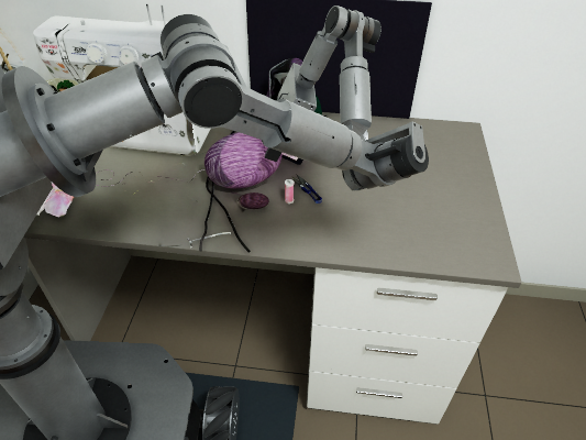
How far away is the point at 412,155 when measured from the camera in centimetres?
72.3

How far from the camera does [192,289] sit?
1890 mm

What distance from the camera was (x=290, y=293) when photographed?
1.881m

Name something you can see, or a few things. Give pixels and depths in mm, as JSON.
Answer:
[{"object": "dark plum yarn ball", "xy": [244, 200], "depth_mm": 1104}]

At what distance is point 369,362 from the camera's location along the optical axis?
1287 mm

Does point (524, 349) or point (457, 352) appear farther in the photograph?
point (524, 349)

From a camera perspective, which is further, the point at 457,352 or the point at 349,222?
the point at 457,352

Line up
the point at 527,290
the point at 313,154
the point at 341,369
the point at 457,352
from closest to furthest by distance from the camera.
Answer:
1. the point at 313,154
2. the point at 457,352
3. the point at 341,369
4. the point at 527,290

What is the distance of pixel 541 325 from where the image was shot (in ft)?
5.856

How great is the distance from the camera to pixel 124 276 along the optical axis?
1934 mm

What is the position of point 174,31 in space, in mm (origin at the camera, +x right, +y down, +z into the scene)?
(-148, -235, 611)

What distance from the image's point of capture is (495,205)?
1.139m

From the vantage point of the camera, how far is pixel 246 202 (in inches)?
43.40

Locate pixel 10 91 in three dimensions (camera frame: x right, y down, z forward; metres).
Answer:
(-0.308, -0.140, 0.536)

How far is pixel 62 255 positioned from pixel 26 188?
881 mm

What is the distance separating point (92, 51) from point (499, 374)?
155.7 cm

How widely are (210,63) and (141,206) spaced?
631 millimetres

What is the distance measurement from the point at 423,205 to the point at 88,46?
2.772 ft
